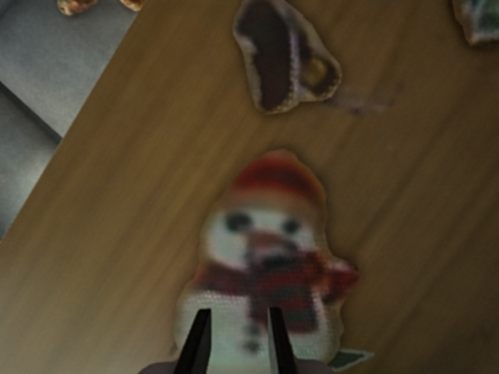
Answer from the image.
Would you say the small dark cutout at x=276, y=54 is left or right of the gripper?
My answer: right.
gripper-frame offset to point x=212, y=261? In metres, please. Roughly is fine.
You'd move 0.02 m left, 0.02 m up and 0.02 m forward.
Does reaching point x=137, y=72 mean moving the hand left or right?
The answer is left.
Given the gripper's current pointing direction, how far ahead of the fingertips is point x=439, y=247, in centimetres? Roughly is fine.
Around 3 cm to go.
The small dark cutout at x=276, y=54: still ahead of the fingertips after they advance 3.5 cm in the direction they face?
No.
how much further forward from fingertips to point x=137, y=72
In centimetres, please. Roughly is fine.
About 3 cm, forward only.
